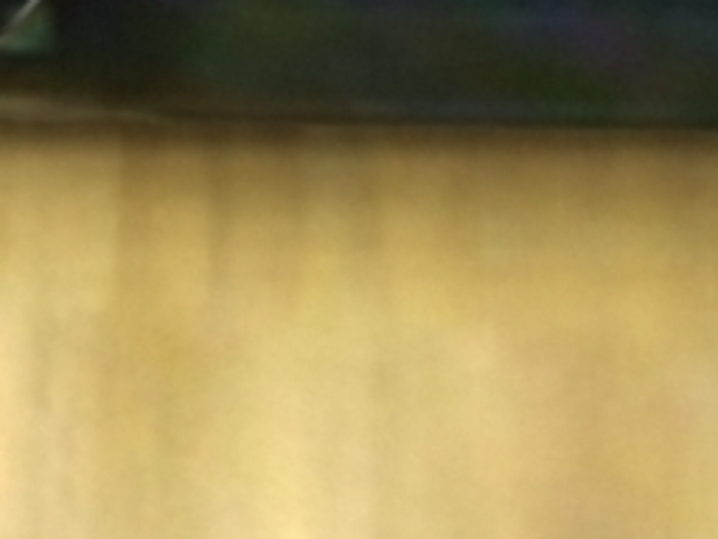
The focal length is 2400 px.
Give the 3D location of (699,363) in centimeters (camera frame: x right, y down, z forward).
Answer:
(3.9, 1.1, 27.9)

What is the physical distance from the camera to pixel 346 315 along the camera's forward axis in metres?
0.28

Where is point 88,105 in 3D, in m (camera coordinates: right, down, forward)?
(-0.032, -0.019, 0.278)

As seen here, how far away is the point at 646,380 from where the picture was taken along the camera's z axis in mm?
278

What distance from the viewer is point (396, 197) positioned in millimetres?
287

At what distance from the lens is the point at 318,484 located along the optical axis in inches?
10.56

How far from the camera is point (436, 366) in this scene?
27.7 centimetres

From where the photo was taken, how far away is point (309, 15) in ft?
0.86

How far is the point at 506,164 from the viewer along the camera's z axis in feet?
0.95

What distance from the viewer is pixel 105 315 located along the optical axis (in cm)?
27.7

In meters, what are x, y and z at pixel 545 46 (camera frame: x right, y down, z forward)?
(0.021, -0.025, 0.270)

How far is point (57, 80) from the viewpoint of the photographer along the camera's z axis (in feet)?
0.90
